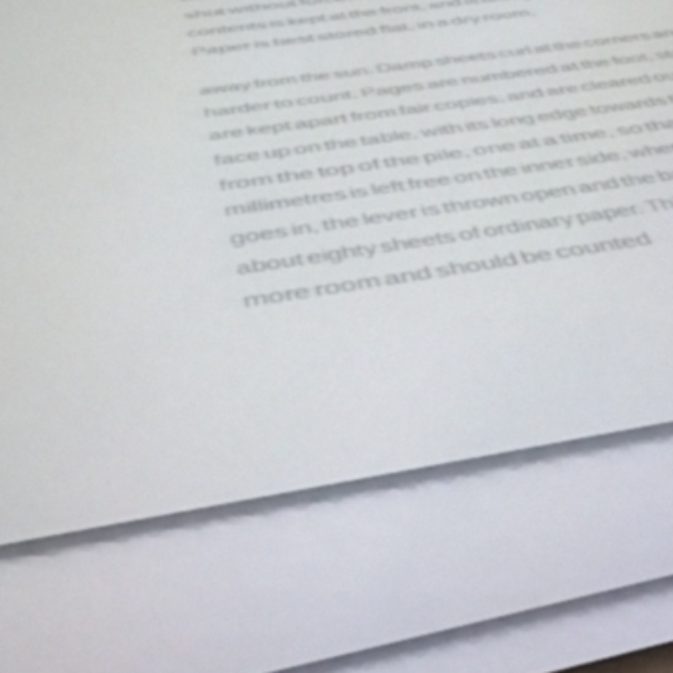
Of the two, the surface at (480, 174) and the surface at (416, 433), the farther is the surface at (480, 174).
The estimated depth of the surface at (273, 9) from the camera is 199mm.
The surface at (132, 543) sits 119mm from the camera.
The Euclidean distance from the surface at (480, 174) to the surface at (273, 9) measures 60mm.
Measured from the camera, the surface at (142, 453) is 125mm away.
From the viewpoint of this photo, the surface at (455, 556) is 116mm away.
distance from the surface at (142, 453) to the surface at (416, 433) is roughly 31mm
